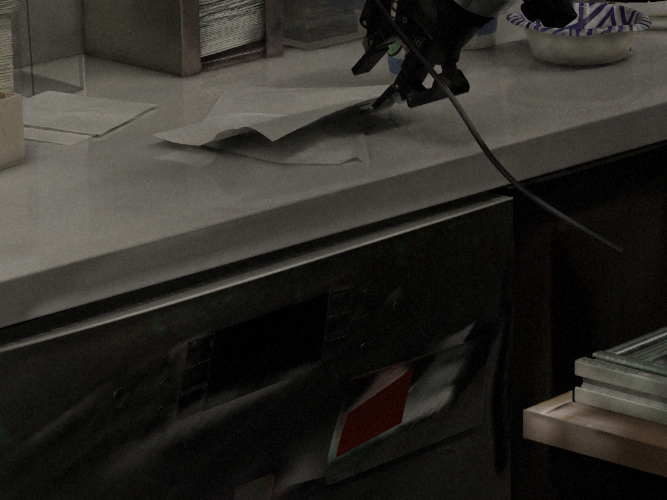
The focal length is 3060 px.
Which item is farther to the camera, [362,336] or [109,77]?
[109,77]

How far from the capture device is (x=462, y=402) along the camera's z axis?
2828 mm

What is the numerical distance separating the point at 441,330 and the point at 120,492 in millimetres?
372

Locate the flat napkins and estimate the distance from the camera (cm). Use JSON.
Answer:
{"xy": [75, 120], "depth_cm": 290.5}

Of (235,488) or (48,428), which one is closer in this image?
(48,428)

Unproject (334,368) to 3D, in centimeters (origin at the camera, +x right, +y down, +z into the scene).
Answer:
(0.1, 10.4, 269.0)

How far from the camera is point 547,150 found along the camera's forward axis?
9.350 feet

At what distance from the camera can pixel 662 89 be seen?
3000 mm

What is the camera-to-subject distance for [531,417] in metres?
2.470

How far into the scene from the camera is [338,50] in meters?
3.197

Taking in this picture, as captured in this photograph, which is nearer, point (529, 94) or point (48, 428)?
point (48, 428)

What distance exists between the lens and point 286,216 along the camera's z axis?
263.5cm

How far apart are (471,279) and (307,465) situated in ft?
0.775

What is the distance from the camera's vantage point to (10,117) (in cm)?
276.1

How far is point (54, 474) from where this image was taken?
2.507 metres

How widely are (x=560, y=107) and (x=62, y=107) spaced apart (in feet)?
1.574

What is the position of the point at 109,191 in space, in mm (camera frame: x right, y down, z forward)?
(-197, -51, 2684)

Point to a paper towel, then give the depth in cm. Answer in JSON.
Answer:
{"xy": [312, 108], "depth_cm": 291.8}

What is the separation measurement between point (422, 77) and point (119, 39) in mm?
481
